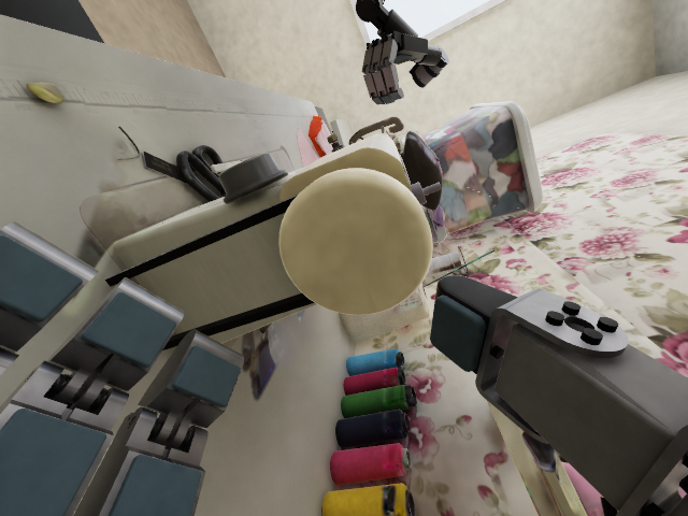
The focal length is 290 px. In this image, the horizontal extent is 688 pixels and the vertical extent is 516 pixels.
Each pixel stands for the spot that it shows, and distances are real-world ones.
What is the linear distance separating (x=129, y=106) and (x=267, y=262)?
224 millimetres

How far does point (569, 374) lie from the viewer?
69 mm

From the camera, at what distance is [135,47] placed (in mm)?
1388

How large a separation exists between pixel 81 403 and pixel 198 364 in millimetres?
33

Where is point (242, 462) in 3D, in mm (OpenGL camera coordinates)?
(-93, -188, -269)

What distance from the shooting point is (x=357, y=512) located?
13.18 inches

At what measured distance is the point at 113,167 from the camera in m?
0.246

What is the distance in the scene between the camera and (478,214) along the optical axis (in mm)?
863

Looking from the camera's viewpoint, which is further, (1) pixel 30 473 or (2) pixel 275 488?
(2) pixel 275 488

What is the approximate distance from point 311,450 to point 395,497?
110mm

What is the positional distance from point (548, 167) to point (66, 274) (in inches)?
60.26

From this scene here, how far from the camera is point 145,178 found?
27.2cm

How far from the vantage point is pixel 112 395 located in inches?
3.80

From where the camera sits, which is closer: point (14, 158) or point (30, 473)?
point (30, 473)

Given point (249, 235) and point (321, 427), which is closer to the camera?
point (249, 235)

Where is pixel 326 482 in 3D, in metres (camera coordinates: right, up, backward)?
(-0.023, -0.291, -0.380)

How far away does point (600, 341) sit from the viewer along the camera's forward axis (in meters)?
0.068
